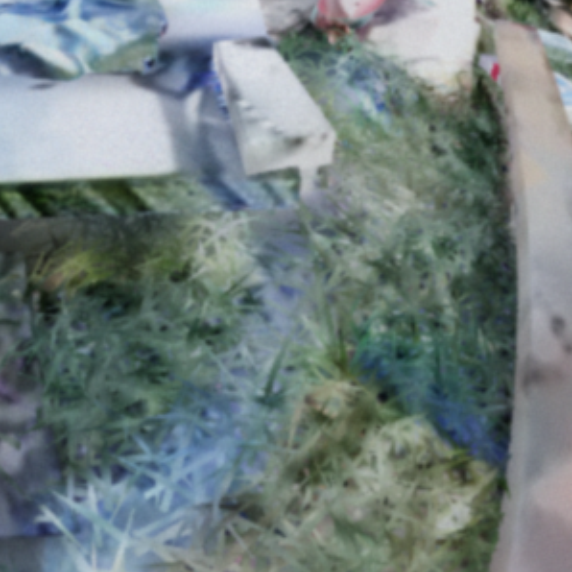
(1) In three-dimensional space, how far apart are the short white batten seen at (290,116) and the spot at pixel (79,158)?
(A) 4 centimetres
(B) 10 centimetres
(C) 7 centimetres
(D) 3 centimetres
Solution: (C)
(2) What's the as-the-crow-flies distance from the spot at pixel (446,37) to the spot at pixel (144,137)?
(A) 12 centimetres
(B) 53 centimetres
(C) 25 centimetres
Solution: (C)
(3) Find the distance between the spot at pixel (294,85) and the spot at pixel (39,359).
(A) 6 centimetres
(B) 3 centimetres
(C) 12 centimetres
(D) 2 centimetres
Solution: (C)
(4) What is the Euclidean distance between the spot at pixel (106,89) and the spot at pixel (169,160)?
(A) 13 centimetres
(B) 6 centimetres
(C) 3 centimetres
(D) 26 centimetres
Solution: (B)
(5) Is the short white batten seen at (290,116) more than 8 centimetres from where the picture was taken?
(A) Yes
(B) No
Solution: (A)
